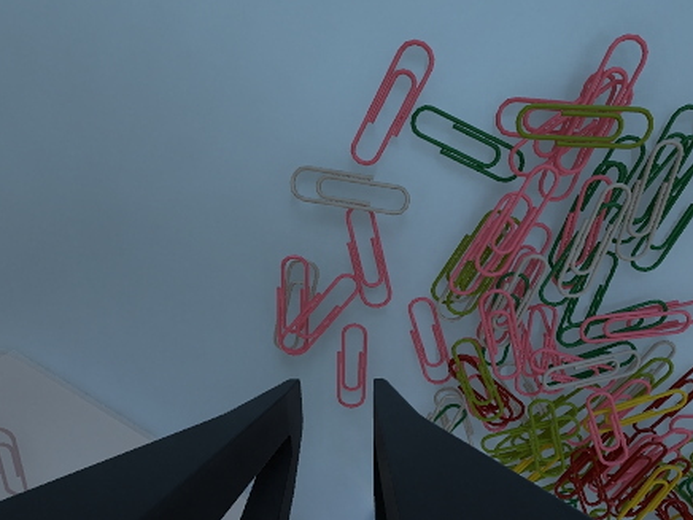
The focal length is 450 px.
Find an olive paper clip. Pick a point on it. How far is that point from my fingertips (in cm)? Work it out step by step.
Where the fingertips would meet: at (337, 401), depth ≈ 11.3 cm
Olive paper clip: at (603, 110), depth ≈ 9.1 cm
Ahead = object depth − fingertip depth = 9.1 − 11.3 = -2.2 cm
Right of the fingertips ≈ 5.6 cm
Down from the fingertips ≈ -6.5 cm
Distance = √(ahead² + right² + down²) = √((-2.2)² + 5.6² + (-6.5)²) = 8.9 cm
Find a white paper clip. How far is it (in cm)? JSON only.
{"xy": [342, 178], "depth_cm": 10.5}
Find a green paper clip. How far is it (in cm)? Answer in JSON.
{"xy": [677, 229], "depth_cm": 10.9}
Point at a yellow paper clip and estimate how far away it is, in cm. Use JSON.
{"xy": [627, 420], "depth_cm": 12.6}
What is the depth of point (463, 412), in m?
0.130
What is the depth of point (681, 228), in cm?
10.9
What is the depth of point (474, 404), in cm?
12.5
